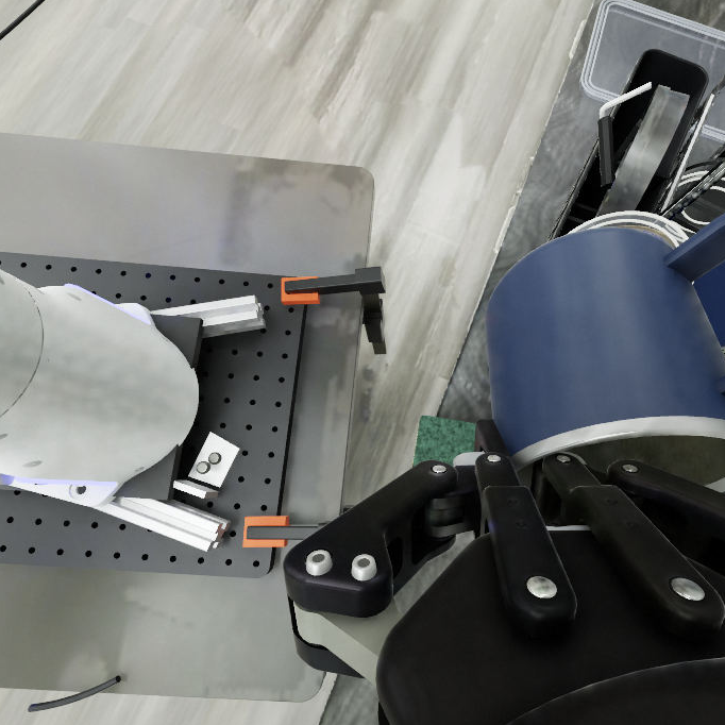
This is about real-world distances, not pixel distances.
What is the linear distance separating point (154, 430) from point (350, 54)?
1.766 m

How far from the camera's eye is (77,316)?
301mm

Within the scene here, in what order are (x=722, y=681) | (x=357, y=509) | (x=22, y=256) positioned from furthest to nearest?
1. (x=22, y=256)
2. (x=357, y=509)
3. (x=722, y=681)

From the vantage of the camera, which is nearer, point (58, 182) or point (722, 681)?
point (722, 681)

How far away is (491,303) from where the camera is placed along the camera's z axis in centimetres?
17.7

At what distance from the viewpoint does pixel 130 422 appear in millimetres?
326

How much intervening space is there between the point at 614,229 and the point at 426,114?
64.26 inches

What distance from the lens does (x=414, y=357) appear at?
124.6 centimetres

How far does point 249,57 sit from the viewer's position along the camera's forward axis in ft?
5.510

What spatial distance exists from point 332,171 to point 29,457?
0.401m

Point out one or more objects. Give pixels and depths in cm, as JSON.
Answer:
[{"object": "dark blue drink container", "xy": [611, 380], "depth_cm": 10.8}]

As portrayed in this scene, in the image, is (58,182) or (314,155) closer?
(58,182)

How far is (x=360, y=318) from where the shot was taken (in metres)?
0.442

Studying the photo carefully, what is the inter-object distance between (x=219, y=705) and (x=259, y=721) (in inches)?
4.60

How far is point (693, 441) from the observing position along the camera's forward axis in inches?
5.45

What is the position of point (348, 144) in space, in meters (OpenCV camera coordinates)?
(-0.016, -0.753, 1.525)

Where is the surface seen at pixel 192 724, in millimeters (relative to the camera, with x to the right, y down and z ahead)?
(-437, 971, 990)

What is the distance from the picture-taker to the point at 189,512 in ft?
1.171
